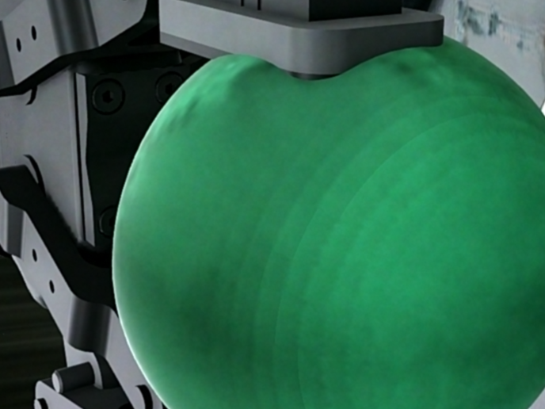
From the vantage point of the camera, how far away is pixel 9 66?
176 mm

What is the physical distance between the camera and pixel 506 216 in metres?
0.10

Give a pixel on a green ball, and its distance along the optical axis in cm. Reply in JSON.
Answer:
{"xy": [362, 250], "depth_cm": 10.1}

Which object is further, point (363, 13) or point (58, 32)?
point (58, 32)

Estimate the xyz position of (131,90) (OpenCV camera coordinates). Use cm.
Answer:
(-2.5, -2.0, 17.1)

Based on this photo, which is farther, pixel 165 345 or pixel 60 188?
pixel 60 188

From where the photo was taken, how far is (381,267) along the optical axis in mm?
101

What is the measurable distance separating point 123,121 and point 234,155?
0.07 m

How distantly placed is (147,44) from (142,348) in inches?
2.40

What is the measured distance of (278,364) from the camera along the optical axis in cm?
10.5

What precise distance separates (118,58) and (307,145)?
0.245 ft

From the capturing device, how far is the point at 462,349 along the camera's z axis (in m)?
0.10

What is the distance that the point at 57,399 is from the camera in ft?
0.67

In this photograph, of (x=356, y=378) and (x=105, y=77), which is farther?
(x=105, y=77)

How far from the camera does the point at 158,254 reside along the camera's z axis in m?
0.11

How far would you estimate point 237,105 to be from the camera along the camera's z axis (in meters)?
0.11

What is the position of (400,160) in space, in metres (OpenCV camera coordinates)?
(0.014, -0.005, 0.103)
